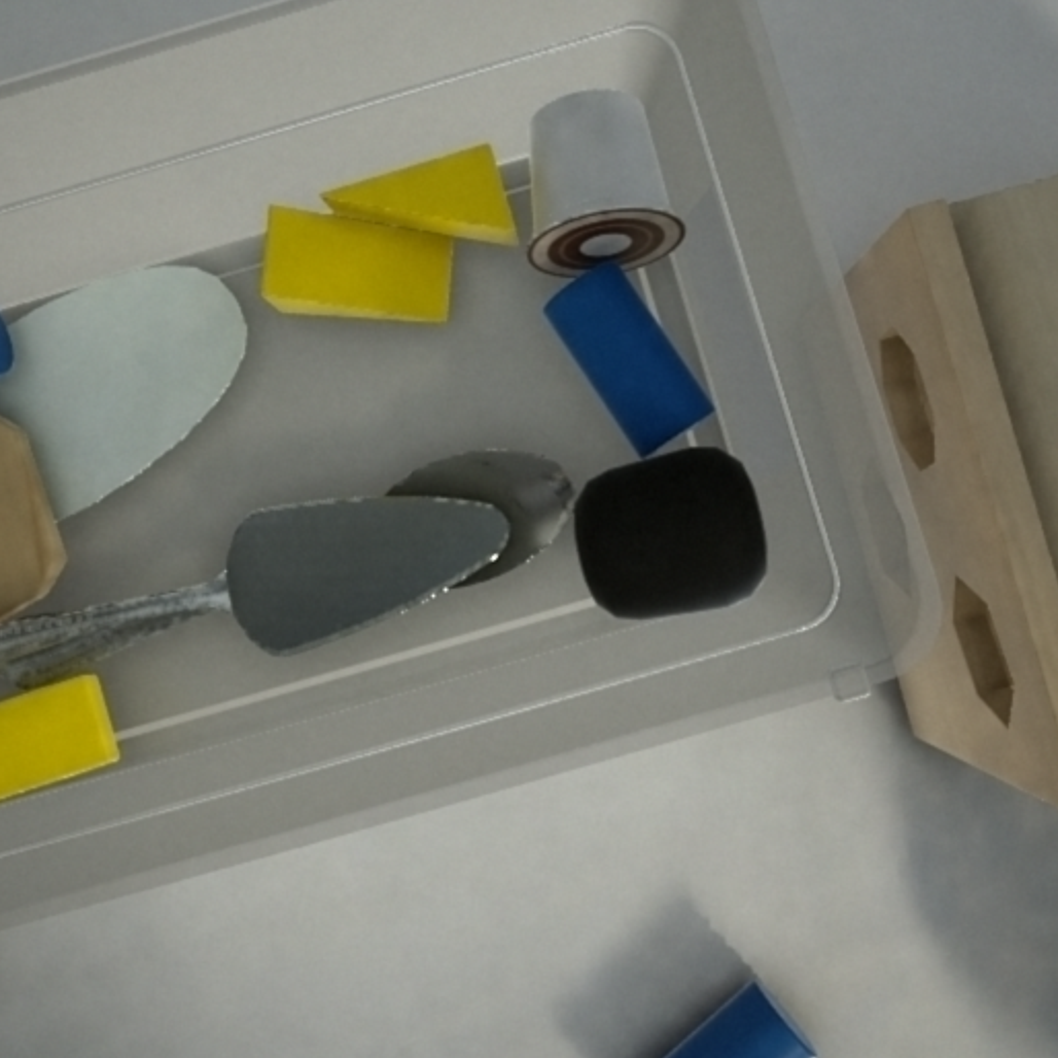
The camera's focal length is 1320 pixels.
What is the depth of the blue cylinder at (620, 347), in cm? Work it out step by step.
True size ≈ 5.8 cm
Edge pixels: (575, 280), (679, 435)
Apparent size = √((679 - 575)² + (435 - 280)²) = 187 px
Depth = focal length · true size / apparent size = 1320 · 5.8 / 187 = 40.9 cm
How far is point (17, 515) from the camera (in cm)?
42.4
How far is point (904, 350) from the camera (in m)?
0.348
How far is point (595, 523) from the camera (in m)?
0.386
